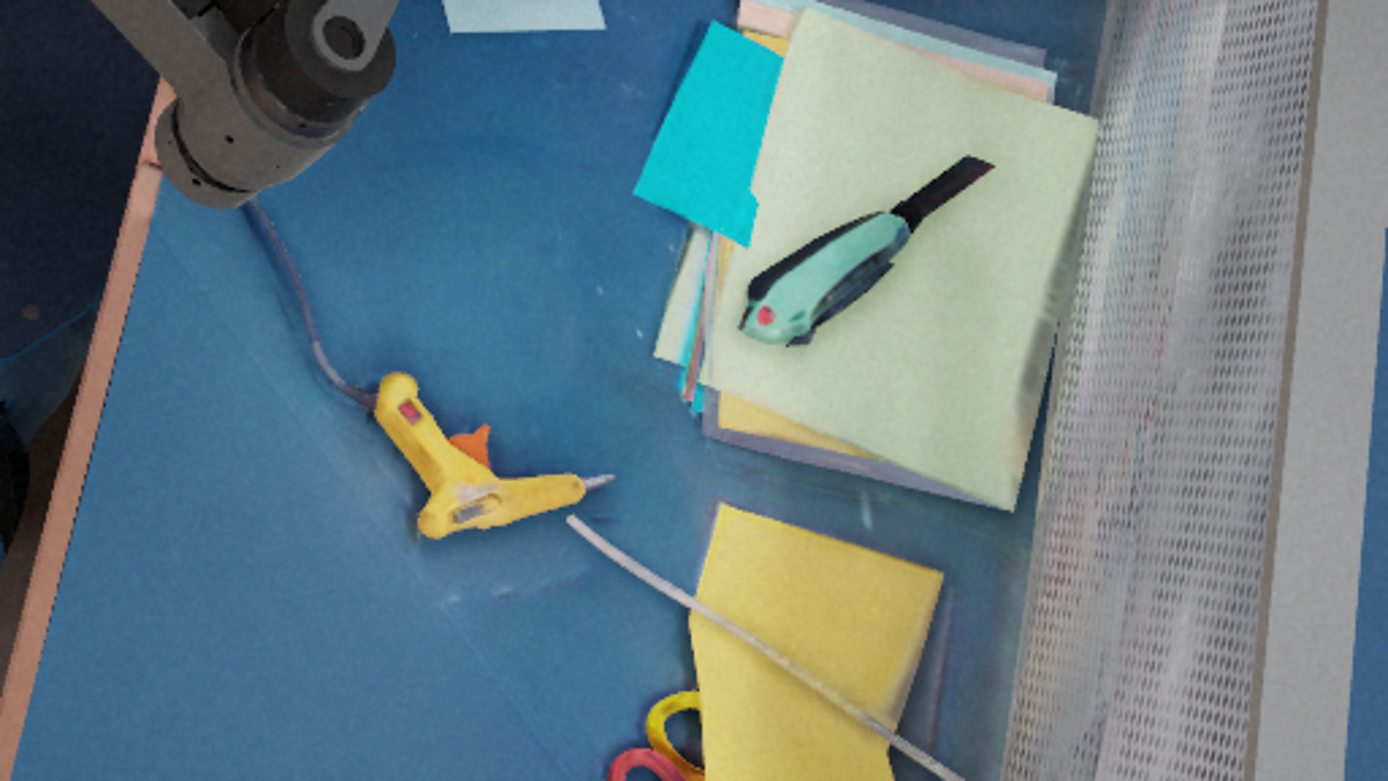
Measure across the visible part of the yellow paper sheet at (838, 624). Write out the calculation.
Physical span ≈ 14.4 cm
Edges: (699, 578), (921, 652)
Span in pixels = sqrt((921 - 699)^2 + (652 - 578)^2) = 234 px
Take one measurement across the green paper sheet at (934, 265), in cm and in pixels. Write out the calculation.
Physical span ≈ 20.5 cm
Edges: (756, 217), (1062, 300)
Span in pixels = sqrt((1062 - 756)^2 + (300 - 217)^2) = 317 px
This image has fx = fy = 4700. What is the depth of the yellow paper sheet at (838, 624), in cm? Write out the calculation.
Depth = focal length * physical span / span in pixels = 4700 * 14.4 / 234 = 289.2 cm
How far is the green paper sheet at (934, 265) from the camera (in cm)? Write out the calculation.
Depth = focal length * physical span / span in pixels = 4700 * 20.5 / 317 = 303.9 cm
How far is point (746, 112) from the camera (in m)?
2.98
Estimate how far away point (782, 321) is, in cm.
289.0
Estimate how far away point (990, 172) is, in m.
3.02
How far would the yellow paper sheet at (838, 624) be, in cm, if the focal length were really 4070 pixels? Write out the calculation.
Depth = focal length * physical span / span in pixels = 4070 * 14.4 / 234 = 250.5 cm
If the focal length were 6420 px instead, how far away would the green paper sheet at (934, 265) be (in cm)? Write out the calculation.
Depth = focal length * physical span / span in pixels = 6420 * 20.5 / 317 = 415.2 cm
